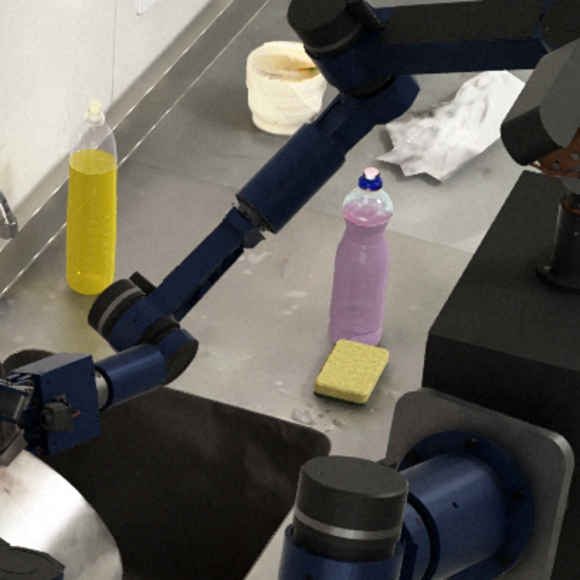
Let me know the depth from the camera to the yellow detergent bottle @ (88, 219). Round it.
3.6 m

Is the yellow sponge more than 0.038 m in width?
yep

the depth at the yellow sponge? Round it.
3.6 m

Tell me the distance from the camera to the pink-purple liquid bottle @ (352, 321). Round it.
3.6 m

